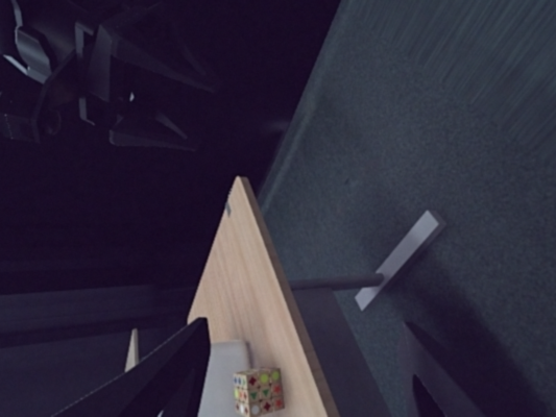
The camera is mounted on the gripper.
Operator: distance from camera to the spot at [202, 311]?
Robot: 0.94 m
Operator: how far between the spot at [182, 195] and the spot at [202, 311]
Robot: 1.15 m
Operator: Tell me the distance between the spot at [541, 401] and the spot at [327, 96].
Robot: 1.35 m
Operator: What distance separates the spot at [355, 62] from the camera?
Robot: 1.43 m
